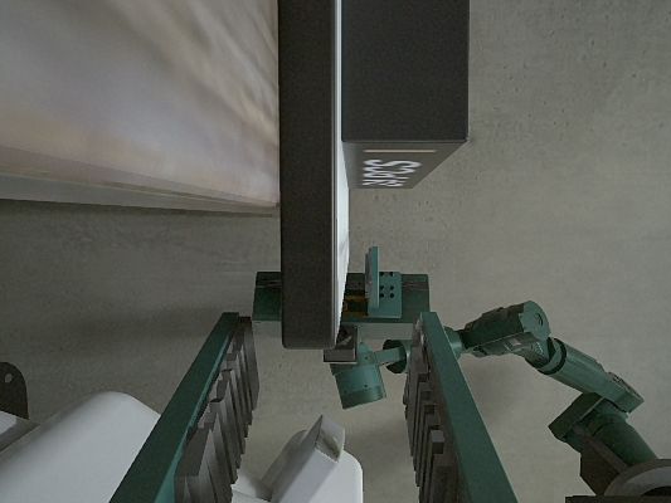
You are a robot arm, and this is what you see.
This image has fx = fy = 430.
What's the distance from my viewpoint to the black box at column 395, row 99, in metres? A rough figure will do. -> 0.13 metres.
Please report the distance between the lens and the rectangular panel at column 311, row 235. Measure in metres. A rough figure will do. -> 0.09 metres.
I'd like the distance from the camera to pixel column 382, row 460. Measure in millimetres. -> 1055 millimetres.
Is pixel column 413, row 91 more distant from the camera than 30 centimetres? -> No.
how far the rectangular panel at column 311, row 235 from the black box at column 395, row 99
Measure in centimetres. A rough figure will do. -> 6 centimetres.
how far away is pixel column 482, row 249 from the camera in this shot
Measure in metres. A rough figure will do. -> 1.01 metres.
